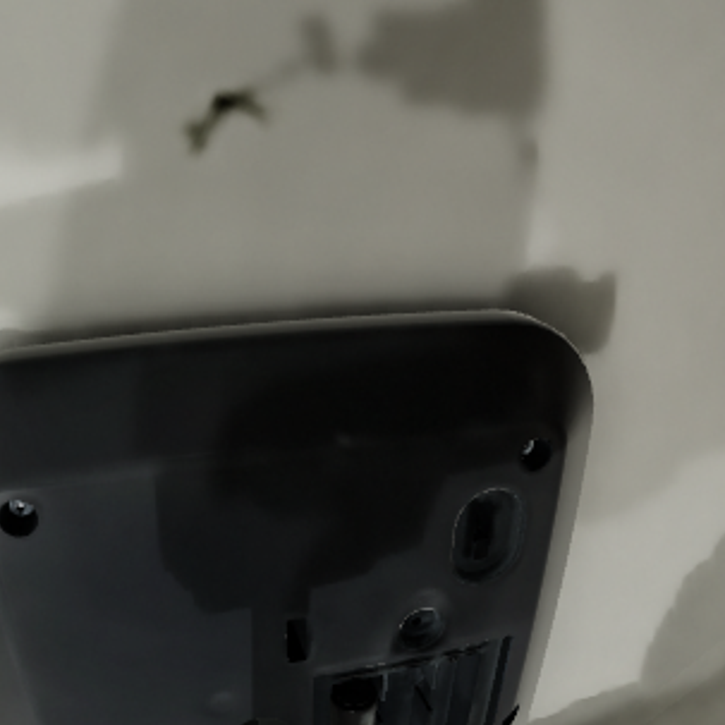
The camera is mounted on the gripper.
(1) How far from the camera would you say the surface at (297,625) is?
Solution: 128 mm
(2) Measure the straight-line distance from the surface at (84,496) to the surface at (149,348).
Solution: 26 mm
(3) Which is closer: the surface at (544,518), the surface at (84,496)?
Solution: The surface at (84,496)
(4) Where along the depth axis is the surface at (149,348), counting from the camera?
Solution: 109 mm
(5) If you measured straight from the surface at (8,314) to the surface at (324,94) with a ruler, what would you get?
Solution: 67 mm
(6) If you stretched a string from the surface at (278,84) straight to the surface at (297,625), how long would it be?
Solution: 101 mm
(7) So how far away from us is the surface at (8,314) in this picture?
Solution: 108 mm
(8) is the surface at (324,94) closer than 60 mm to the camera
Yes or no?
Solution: No
